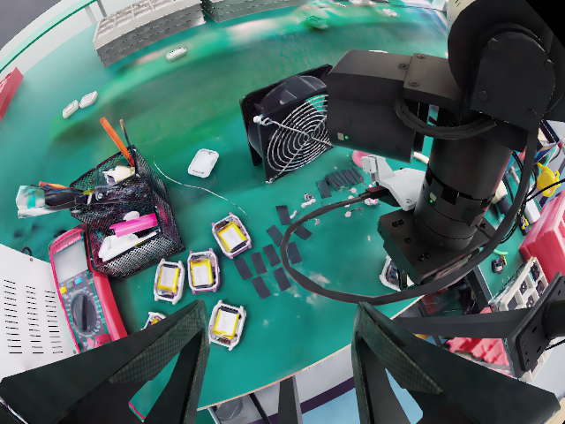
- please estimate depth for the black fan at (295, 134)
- Approximately 26.6cm.
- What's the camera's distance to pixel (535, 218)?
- Pixel (535, 218) sits about 53.3cm away.
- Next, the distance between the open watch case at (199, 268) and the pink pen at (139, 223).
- It's about 8.9cm.
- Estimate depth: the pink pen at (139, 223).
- Depth: 25.1cm.
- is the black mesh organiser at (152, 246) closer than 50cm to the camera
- Yep
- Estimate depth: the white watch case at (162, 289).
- Approximately 25.6cm.
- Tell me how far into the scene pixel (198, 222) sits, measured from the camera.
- 30.1cm or so.
